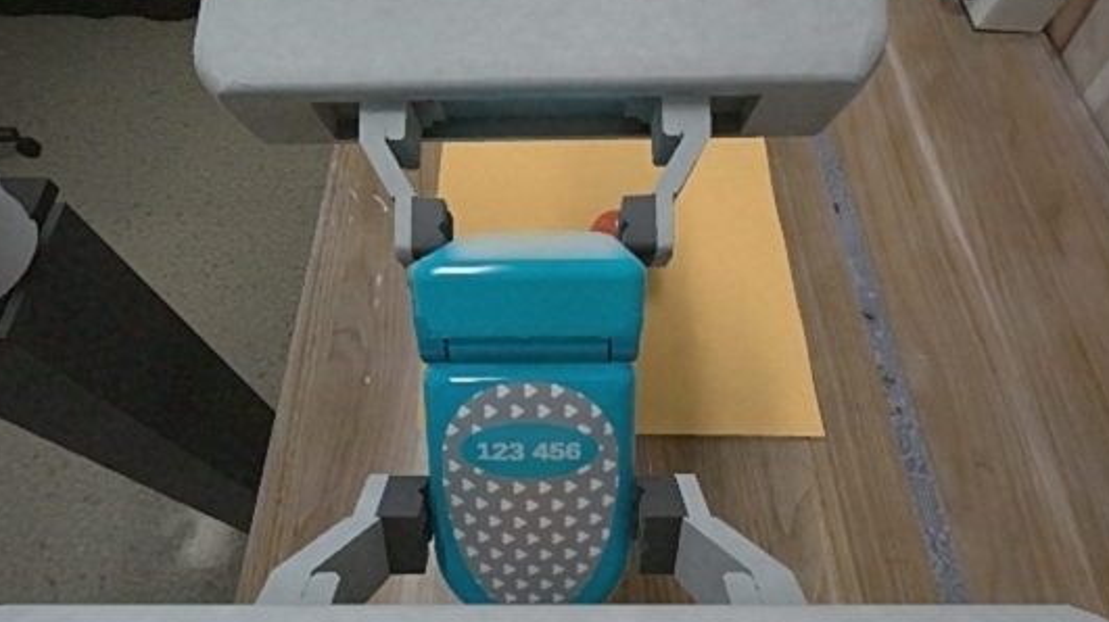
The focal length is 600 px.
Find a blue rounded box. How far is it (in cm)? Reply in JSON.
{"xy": [493, 458], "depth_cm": 13.6}
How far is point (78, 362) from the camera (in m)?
0.559
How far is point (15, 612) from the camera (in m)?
0.099
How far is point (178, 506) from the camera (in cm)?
128.8
